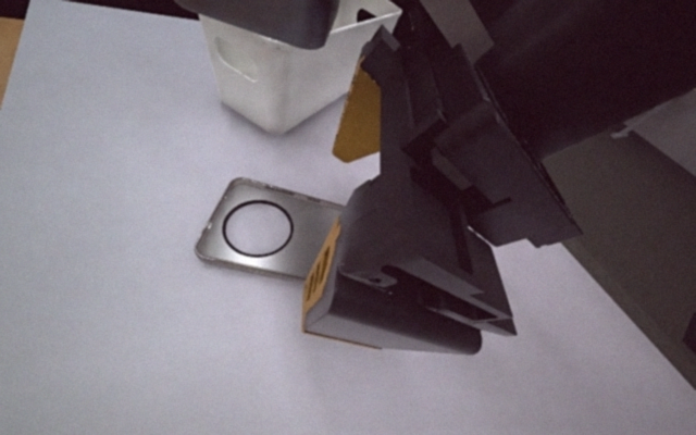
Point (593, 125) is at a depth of 5.9 cm.
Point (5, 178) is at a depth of 15.4 cm.
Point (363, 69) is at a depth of 12.2 cm.
